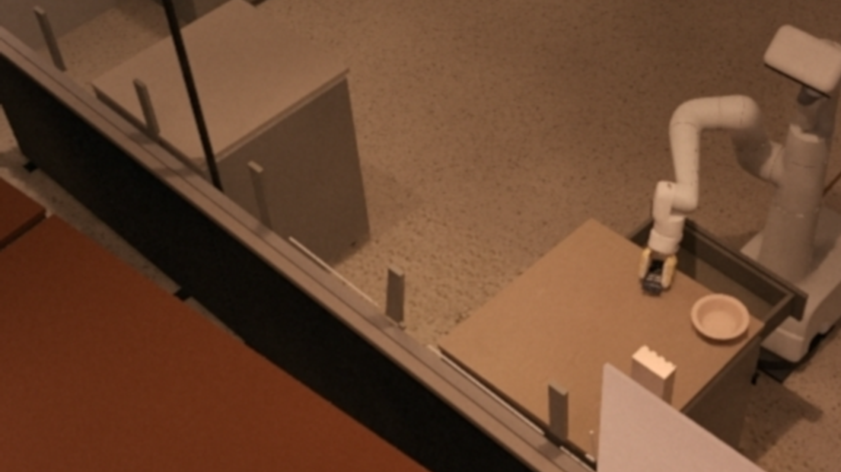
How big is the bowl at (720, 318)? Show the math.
Physical size: about 15.6 cm
Opposite edges: (692, 316), (748, 316)
Apparent size = 748 - 692 = 56 px
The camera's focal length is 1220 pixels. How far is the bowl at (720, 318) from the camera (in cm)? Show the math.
Distance = focal length * physical size / apparent size = 1220 * 15.6 / 56 = 339.9 cm
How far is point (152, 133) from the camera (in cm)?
415.0
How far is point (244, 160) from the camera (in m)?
4.15
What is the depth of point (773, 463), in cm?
416.2
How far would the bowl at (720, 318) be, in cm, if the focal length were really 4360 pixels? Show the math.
Distance = focal length * physical size / apparent size = 4360 * 15.6 / 56 = 1214.6 cm
